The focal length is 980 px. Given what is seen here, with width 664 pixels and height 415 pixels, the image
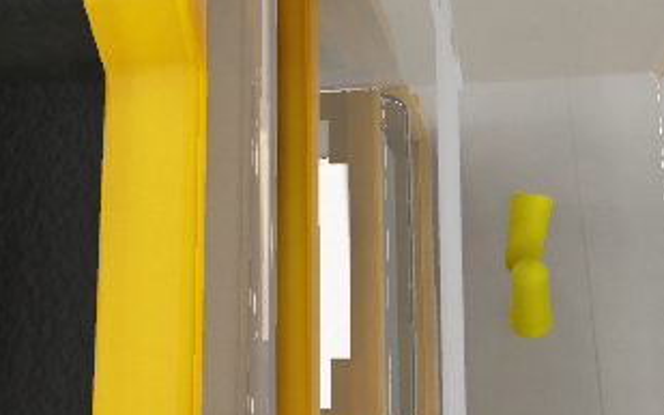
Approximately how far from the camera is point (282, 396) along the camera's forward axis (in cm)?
21.2

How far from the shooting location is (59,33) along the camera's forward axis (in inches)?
5.18

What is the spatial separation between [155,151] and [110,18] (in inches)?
0.72

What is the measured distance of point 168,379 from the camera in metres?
0.12

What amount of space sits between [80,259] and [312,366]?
94 millimetres

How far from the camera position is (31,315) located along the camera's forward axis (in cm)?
13.0

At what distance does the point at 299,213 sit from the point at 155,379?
0.322ft

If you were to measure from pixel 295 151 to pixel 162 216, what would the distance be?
96 mm

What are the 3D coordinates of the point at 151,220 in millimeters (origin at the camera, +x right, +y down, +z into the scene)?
(-24, 2, 128)

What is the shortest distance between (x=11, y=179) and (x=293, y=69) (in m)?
0.10

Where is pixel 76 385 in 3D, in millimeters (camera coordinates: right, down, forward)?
(-33, 23, 127)

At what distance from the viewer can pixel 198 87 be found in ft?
0.43

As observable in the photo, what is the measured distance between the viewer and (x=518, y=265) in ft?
0.92

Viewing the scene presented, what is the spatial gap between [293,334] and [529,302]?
9.4cm

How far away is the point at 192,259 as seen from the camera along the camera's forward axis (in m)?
0.13

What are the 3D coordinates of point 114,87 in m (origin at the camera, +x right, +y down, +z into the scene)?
(-0.029, -0.016, 0.133)

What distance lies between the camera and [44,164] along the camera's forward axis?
0.13 m

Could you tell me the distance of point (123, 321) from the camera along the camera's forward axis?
0.13 m
